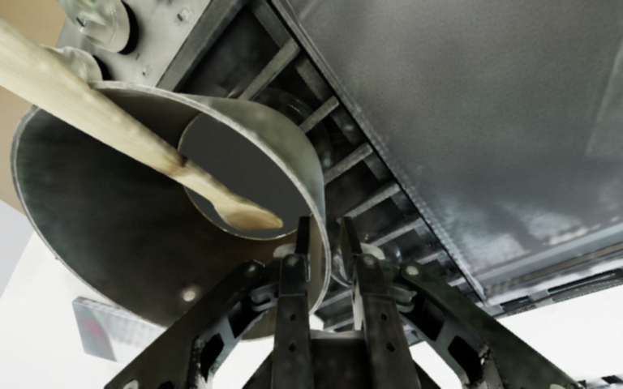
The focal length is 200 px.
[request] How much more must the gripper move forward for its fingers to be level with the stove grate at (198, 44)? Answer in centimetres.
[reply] 11.1cm
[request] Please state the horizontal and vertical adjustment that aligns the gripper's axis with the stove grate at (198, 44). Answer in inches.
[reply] 4.5in left, 5.0in up
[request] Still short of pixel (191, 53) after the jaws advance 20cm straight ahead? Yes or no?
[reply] no
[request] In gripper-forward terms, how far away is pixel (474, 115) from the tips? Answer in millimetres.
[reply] 89mm
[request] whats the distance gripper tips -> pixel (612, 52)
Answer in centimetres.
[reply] 27.3cm
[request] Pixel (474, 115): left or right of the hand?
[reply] right
